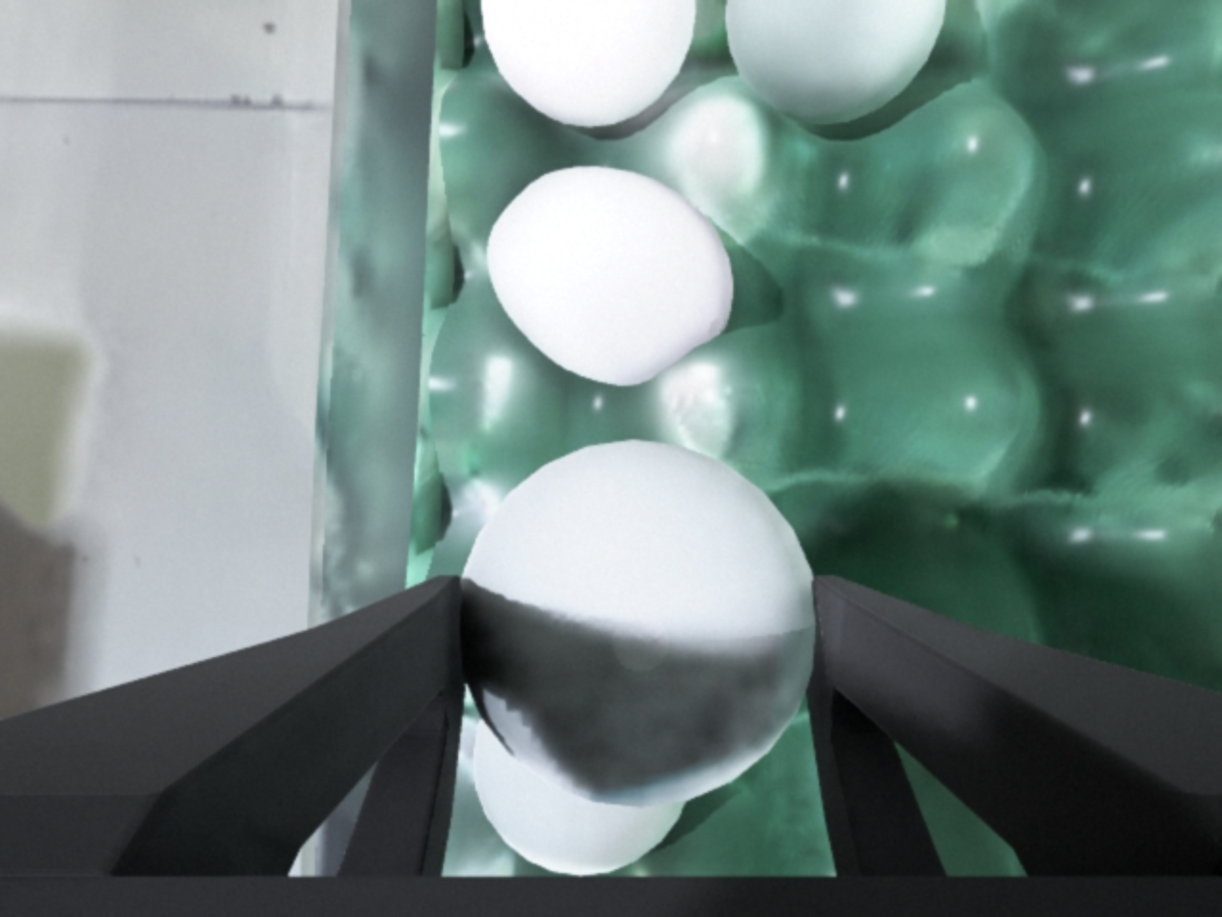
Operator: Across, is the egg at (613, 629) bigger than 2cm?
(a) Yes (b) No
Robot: a
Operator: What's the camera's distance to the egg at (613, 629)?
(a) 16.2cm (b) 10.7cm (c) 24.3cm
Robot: b
